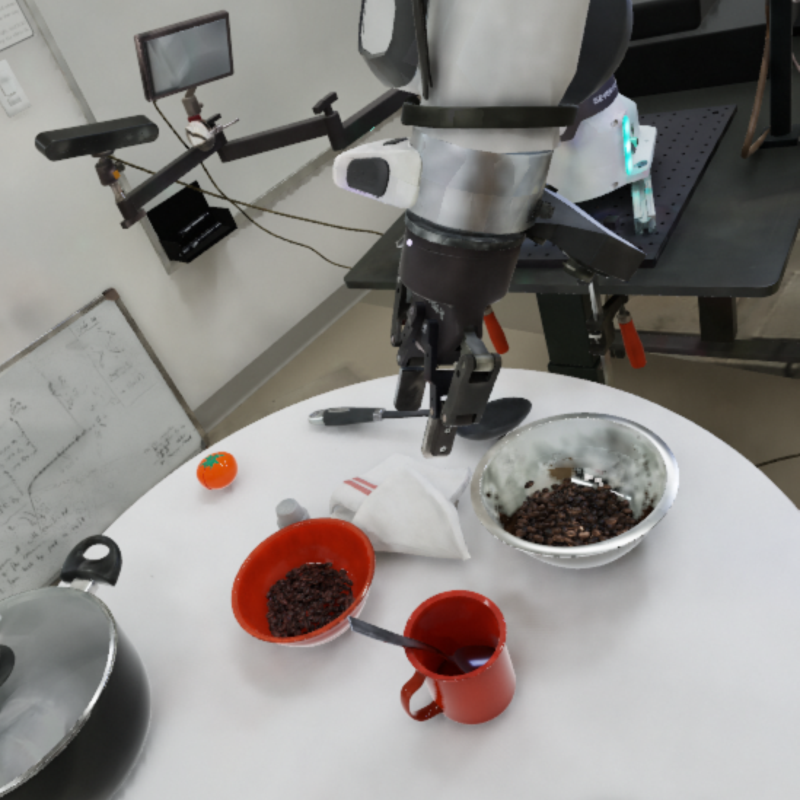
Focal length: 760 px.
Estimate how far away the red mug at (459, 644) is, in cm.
66.1
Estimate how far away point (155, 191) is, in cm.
114.2
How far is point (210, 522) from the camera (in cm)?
101.4
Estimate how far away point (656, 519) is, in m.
0.686
